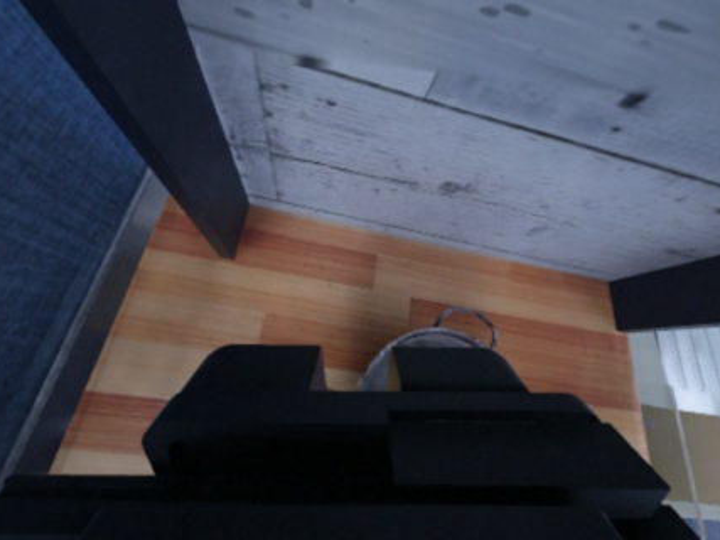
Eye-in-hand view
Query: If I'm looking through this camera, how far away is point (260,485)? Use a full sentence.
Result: From the lens, point (260,485) is about 32 mm away.
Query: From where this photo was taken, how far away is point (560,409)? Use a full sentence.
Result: From the look of it, point (560,409) is 35 mm from the camera.
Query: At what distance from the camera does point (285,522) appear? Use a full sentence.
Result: The photo places point (285,522) at a depth of 23 mm.
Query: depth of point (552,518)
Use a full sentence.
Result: Point (552,518) sits 24 mm from the camera.
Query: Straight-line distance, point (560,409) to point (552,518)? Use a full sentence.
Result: The distance from point (560,409) to point (552,518) is 14 mm.
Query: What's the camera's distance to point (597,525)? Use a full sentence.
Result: Looking through the camera, point (597,525) is about 23 mm away.
